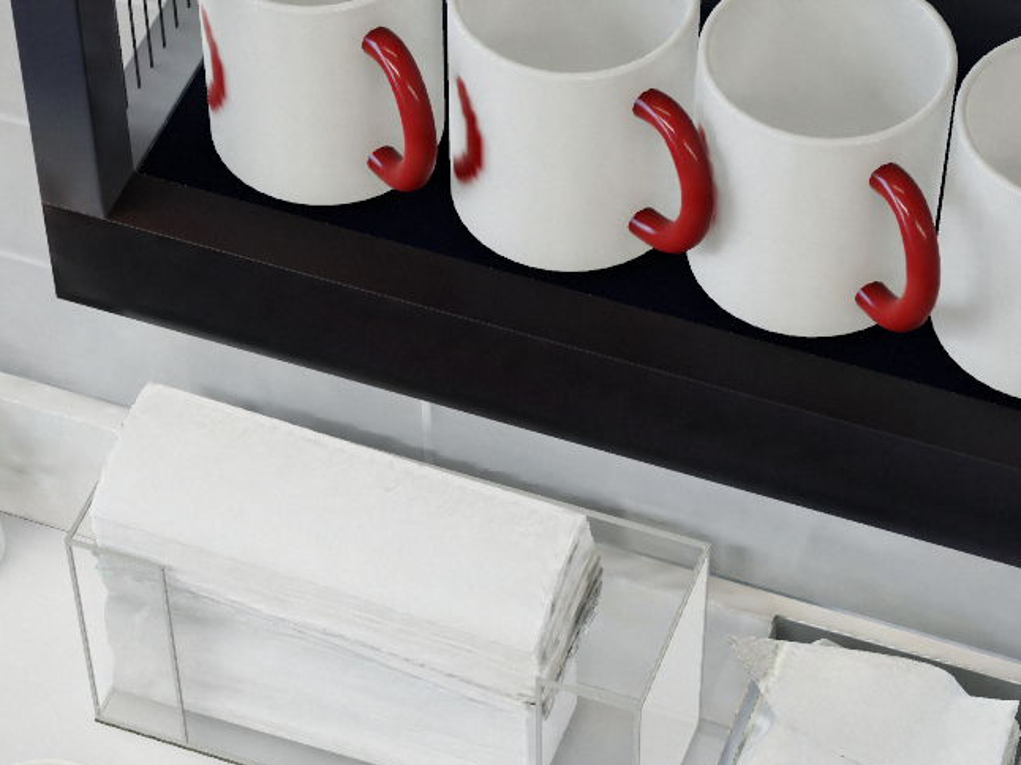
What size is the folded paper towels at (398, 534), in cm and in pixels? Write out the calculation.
True span ≈ 23.3 cm
Edges: (114, 445), (556, 584)
Span in pixels = √((556 − 114)² + (584 − 445)²) = 463 px
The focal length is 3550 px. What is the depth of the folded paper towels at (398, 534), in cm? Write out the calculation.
Distance = focal length × true span ÷ span in pixels = 3550 × 23.3 ÷ 463 = 178.7 cm
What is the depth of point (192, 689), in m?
1.883
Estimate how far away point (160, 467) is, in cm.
175.4
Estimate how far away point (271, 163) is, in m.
1.213
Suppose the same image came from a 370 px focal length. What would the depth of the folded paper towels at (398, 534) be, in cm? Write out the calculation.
Distance = focal length × true span ÷ span in pixels = 370 × 23.3 ÷ 463 = 18.6 cm
